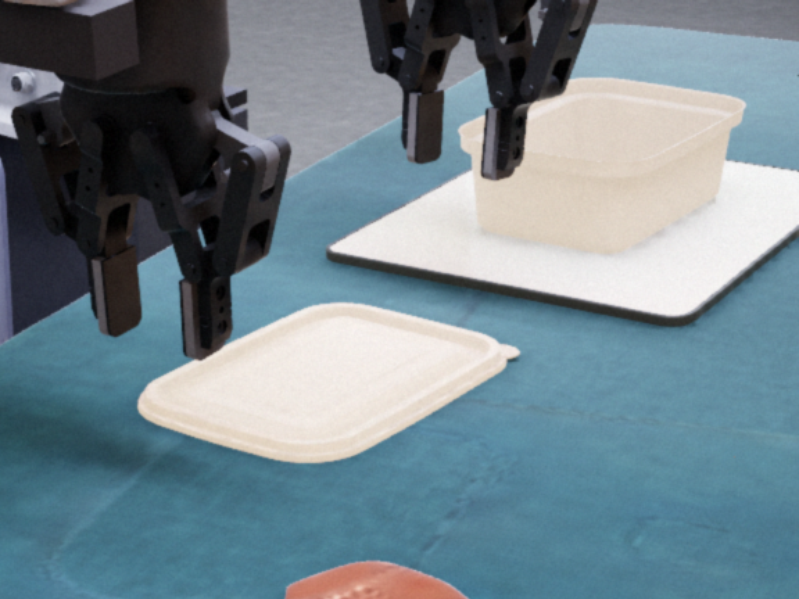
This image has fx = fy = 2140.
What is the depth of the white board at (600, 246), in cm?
124.2
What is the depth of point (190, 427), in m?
0.996
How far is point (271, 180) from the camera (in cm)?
87.4
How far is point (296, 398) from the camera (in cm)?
101.6
